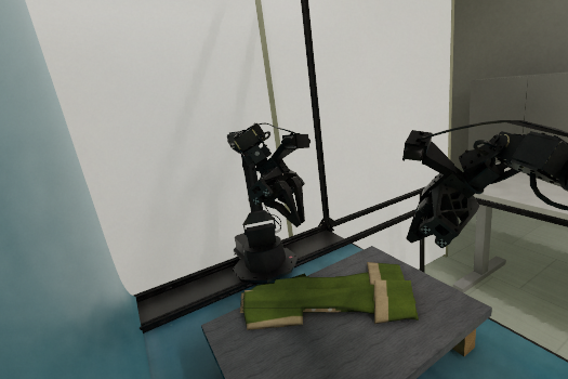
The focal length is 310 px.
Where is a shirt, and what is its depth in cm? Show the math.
Location: (393, 289)
Opposite edges: (241, 299), (412, 290)
Apparent span = sqrt((412 - 241)^2 + (299 - 290)^2) = 171 px
Real span: about 38.7 cm
Distance from the camera = focal length * real span / apparent span = 310 * 38.7 / 171 = 70.2 cm
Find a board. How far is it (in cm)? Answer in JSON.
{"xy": [346, 353], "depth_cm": 57.2}
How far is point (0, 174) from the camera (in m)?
0.266
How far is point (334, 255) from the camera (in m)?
1.113
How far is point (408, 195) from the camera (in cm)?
156.0
